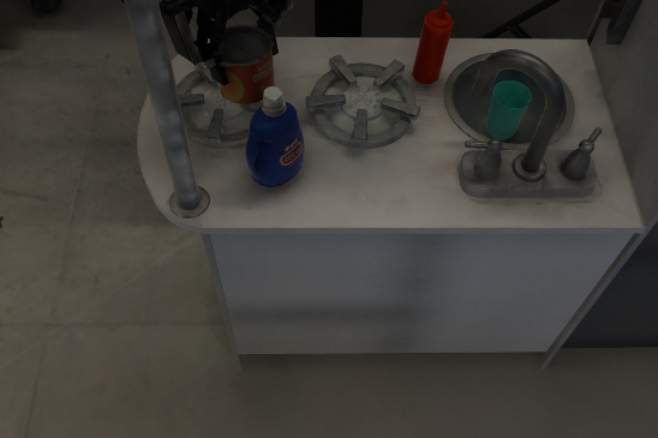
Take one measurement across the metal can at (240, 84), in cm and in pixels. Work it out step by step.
Actual size ≈ 6.2 cm
Endpoints: (220, 92), (273, 73)
Apparent size = sqrt((273 - 220)^2 + (92 - 73)^2) = 56 px
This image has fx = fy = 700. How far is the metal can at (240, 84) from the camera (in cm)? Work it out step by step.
Distance = focal length * actual size / apparent size = 700 * 6.2 / 56 = 77.5 cm
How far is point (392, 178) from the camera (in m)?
0.809
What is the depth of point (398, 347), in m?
1.084
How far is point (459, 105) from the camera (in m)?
0.918
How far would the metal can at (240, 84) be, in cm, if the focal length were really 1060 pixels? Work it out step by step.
Distance = focal length * actual size / apparent size = 1060 * 6.2 / 56 = 117.4 cm
